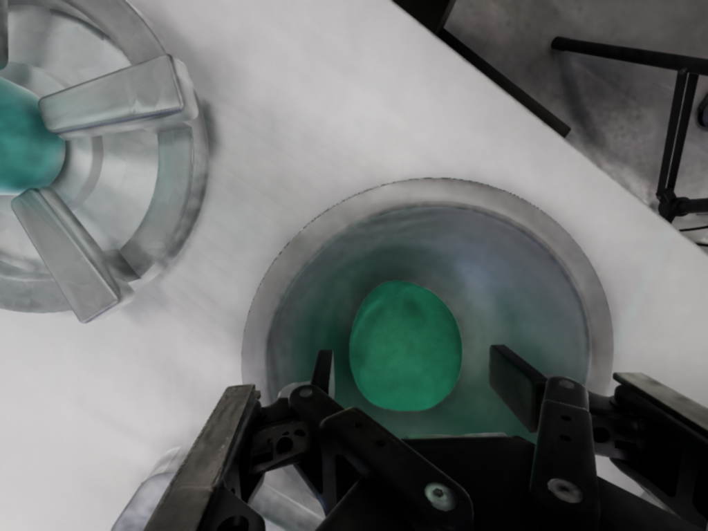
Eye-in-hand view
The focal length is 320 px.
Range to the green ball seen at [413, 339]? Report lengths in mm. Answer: About 146 mm
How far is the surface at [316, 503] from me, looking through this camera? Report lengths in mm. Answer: About 155 mm
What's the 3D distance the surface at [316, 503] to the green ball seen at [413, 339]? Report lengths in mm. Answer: About 94 mm
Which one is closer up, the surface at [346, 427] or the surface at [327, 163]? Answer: The surface at [346, 427]
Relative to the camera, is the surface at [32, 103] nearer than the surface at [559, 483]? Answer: No
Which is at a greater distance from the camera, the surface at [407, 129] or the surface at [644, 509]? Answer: The surface at [407, 129]
